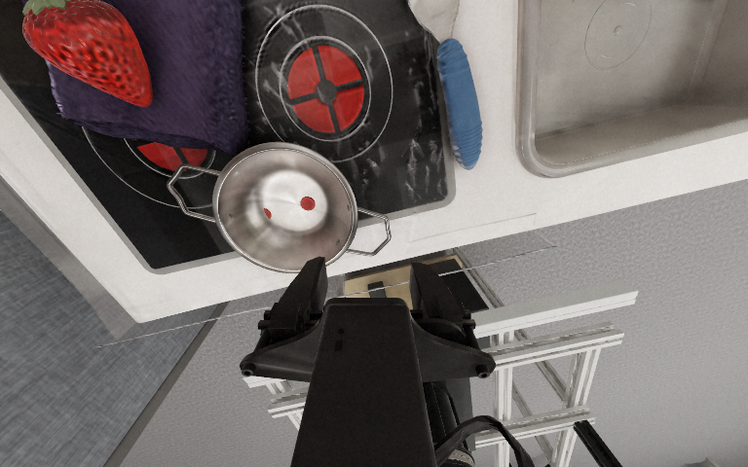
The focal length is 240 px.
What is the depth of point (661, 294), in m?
1.187
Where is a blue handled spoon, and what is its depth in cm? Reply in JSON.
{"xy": [466, 130], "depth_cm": 16.9}
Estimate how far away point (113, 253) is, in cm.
21.0
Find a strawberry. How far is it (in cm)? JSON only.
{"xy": [85, 41], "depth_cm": 10.8}
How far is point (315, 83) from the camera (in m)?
0.162
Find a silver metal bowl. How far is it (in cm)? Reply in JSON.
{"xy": [302, 171], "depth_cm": 18.3}
